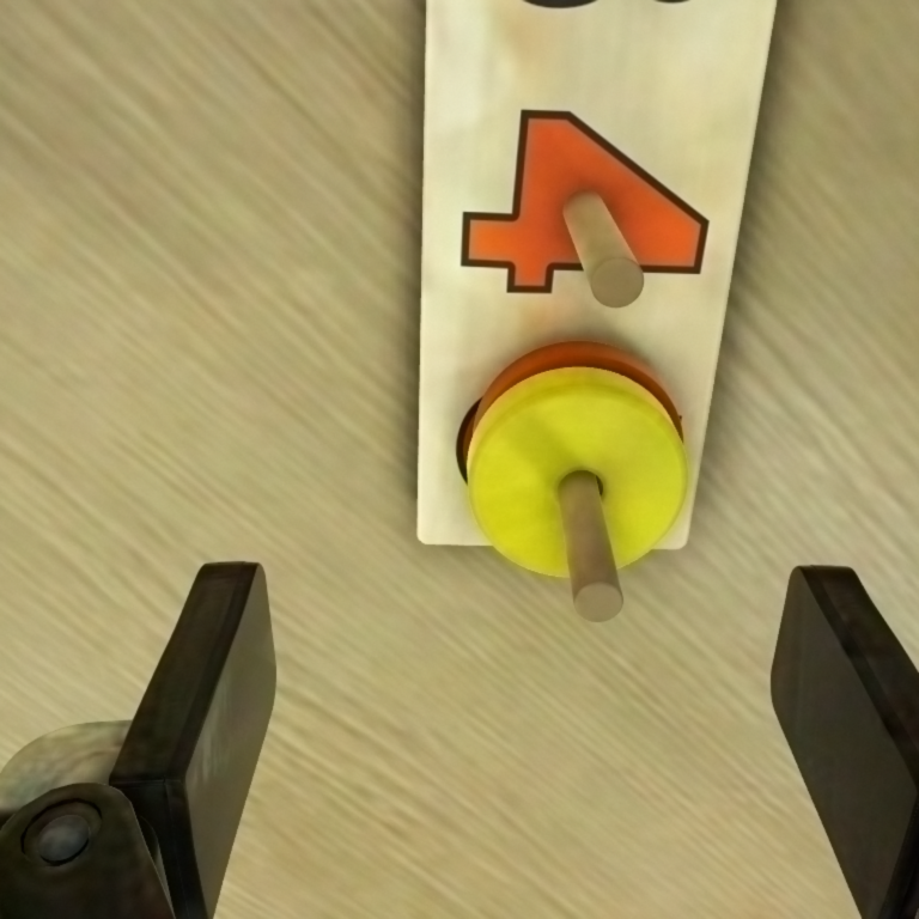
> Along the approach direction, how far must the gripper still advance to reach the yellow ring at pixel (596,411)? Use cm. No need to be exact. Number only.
3
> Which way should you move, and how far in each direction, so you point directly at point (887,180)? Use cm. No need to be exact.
right by 7 and up by 4
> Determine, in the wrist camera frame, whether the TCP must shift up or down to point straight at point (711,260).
up
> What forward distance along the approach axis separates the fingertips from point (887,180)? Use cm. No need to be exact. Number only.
7
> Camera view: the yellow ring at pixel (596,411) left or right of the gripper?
right
